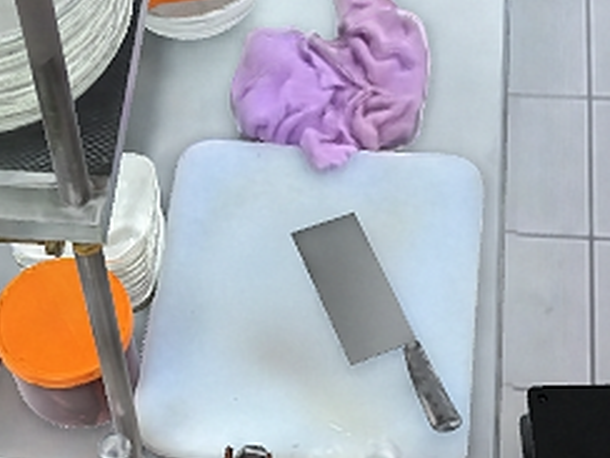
A string stretched from the white cutting board near 213,344 to the cleaver knife near 361,311 would measure 0.16 meters.
The estimated depth of the cleaver knife near 361,311 from the camera is 1.60 meters.
The depth of the purple cloth near 361,76 is 1.77 meters.
The estimated distance from the spot at 113,324 to the spot at 53,218 is 0.19 meters.
The range from the camera to the white cutting board near 213,344 is 1.59 meters.
Between the spot at 53,218 and the spot at 153,249, the greater distance from the camera belongs to the spot at 153,249.
